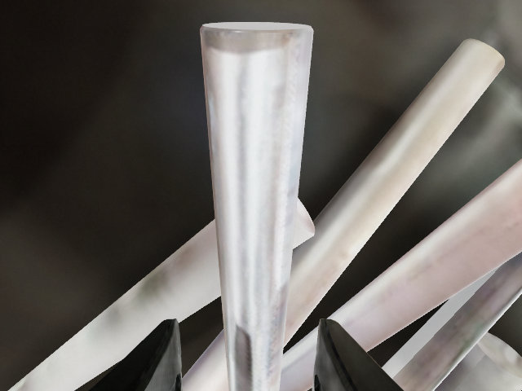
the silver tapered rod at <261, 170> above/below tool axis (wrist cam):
Up 0.041 m
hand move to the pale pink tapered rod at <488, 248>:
Right 0.073 m / up 0.006 m / forward 0.031 m
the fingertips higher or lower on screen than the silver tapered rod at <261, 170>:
Lower
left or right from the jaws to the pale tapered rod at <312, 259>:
Right
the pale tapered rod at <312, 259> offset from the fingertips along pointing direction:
0.035 m
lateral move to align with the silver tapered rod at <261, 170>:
Right 0.004 m
